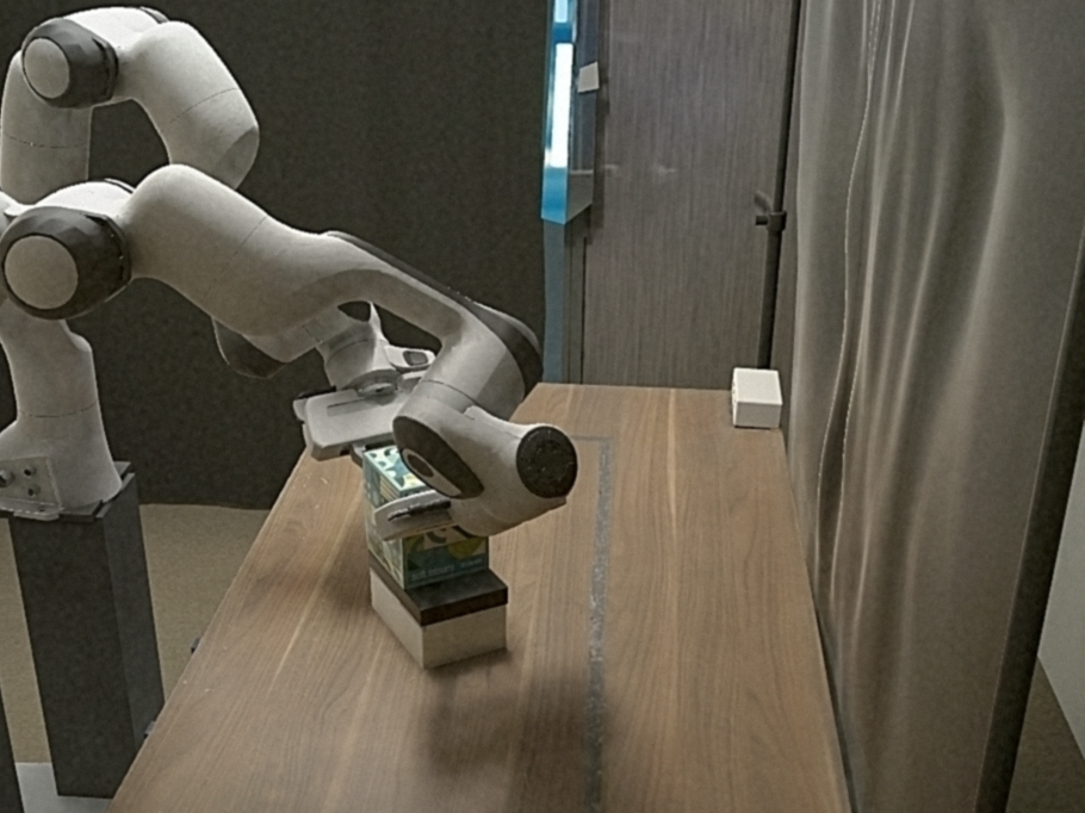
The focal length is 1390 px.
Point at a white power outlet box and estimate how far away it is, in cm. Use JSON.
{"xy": [761, 398], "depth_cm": 218.0}
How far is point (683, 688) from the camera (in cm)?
156.3
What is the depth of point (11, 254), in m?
1.234
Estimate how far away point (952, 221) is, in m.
1.115
